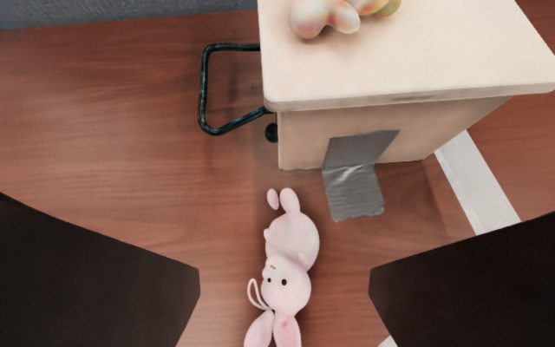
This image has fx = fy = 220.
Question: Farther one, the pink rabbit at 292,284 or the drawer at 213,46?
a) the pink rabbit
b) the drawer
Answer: b

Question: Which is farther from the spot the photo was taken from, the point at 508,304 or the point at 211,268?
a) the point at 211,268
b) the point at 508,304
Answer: a

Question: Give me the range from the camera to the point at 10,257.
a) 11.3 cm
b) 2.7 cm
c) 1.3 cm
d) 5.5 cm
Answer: b

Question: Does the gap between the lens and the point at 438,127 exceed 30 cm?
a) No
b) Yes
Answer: a

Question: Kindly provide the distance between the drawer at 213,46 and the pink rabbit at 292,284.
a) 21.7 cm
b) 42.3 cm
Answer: a

